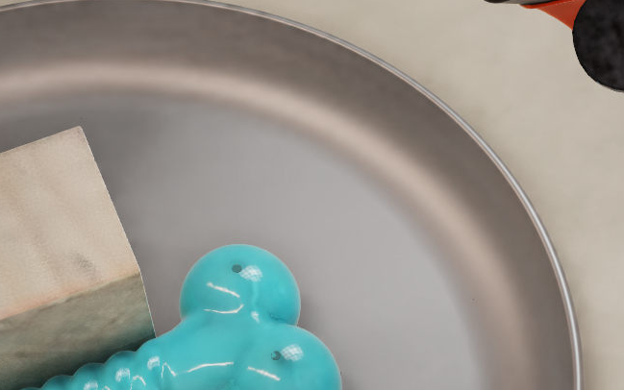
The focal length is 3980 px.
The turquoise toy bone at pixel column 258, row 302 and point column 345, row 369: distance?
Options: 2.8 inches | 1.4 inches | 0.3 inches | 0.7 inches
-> 1.4 inches
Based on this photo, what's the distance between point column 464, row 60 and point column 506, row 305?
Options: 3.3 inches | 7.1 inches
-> 3.3 inches
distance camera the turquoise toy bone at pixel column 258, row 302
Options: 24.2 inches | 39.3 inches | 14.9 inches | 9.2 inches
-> 39.3 inches
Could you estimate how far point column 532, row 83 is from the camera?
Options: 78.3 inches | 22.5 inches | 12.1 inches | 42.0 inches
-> 42.0 inches
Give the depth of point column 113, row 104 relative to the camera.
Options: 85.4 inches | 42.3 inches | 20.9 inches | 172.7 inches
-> 42.3 inches
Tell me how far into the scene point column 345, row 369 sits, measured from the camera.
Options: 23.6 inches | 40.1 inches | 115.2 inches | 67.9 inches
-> 40.1 inches
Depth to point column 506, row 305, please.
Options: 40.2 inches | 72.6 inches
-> 40.2 inches
